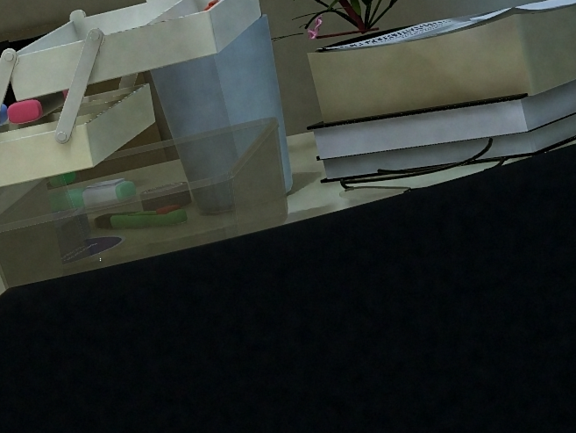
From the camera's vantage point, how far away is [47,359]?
1.072 m

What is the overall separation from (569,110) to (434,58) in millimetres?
99

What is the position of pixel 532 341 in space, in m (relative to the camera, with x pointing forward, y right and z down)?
(1.079, 0.081, 0.041)

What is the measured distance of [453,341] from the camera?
3.531ft

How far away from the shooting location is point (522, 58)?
217.8cm

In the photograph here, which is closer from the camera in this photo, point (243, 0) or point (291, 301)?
point (291, 301)

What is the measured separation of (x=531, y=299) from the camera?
1.075 m

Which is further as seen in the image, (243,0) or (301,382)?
(243,0)

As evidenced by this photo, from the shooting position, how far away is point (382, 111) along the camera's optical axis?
2.269m

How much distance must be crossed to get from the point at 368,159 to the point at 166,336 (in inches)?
48.39

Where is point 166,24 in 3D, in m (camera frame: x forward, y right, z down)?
(1.877, -0.070, -0.111)

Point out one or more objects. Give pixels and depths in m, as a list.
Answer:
- book (398, 135): 2.260 m
- black eyeglasses (387, 190): 2.163 m

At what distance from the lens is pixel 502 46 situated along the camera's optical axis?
2186 mm

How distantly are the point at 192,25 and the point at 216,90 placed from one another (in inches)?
15.50

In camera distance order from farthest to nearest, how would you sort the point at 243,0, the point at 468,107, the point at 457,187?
the point at 468,107, the point at 243,0, the point at 457,187

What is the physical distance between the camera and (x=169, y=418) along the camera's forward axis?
3.540 ft

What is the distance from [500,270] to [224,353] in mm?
95

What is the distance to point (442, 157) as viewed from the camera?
224.7cm
